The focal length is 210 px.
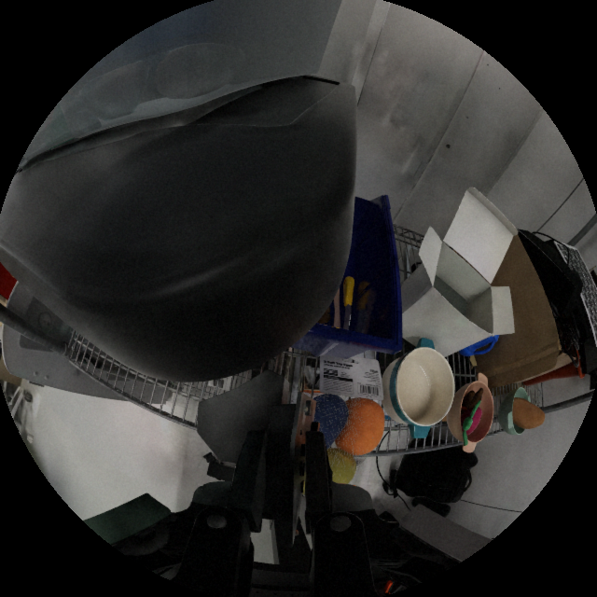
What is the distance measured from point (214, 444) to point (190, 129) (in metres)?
0.154

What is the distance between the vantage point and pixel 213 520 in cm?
2.8

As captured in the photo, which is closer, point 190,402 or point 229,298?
point 229,298

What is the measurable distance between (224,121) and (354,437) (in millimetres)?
320

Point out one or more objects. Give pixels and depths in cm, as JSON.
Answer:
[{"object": "white cardboard box", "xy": [436, 311], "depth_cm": 26.4}, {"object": "white pot", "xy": [428, 397], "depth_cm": 30.7}]

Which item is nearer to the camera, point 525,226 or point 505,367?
point 505,367

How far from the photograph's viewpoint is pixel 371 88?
53.3cm

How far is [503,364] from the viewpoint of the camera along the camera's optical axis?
0.278m

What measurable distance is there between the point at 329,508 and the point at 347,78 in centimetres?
107.6

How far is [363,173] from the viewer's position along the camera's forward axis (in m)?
0.928

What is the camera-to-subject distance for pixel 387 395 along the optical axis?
27.6 cm

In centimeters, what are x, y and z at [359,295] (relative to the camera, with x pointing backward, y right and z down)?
(-34.3, 10.1, -0.5)

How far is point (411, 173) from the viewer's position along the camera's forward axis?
33.70 inches

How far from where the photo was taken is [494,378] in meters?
0.292

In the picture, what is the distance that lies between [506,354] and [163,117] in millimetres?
568

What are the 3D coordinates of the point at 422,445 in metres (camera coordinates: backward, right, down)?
(-0.798, 0.645, 0.767)

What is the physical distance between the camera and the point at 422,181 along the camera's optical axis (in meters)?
0.880

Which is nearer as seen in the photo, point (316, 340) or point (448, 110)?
point (316, 340)
